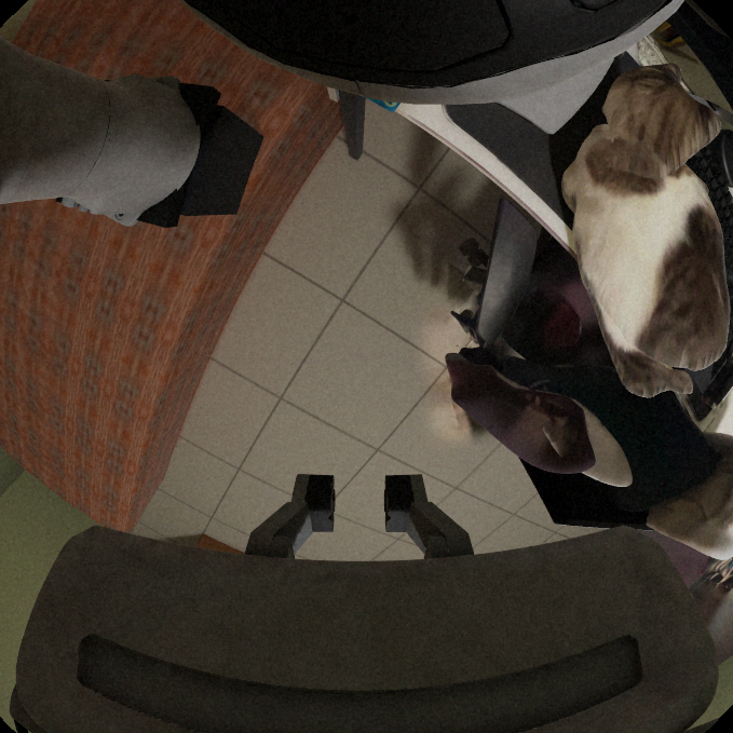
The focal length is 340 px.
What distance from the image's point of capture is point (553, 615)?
0.062m

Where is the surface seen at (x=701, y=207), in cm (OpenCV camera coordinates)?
(33.5, -16.0, 20.0)

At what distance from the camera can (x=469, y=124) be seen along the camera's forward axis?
303 millimetres

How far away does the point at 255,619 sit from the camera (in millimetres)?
65

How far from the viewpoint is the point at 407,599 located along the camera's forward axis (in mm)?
72

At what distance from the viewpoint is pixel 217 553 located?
8.3cm

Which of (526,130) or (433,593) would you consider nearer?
(433,593)

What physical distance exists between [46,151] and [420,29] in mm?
251

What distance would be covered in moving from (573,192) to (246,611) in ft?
1.408

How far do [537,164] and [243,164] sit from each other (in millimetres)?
406

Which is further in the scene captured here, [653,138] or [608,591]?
[653,138]

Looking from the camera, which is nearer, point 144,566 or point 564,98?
point 144,566

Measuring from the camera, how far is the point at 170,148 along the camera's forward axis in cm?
25.1

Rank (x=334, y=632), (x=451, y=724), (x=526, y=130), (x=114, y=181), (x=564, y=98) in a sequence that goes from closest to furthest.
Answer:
(x=451, y=724) → (x=334, y=632) → (x=564, y=98) → (x=114, y=181) → (x=526, y=130)

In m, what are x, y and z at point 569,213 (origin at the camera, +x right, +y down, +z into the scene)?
(0.249, -0.188, 0.342)

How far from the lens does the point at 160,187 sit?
28.2 cm

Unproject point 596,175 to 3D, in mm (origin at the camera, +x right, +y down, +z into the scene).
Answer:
(225, -187, 247)

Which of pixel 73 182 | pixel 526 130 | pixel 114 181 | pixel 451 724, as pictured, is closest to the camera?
pixel 451 724

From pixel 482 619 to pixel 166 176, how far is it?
407 mm

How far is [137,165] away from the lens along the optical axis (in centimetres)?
22.5

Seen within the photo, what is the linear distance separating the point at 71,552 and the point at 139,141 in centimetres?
30.8

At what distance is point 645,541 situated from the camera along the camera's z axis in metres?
0.075

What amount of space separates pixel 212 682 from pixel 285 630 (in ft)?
0.076
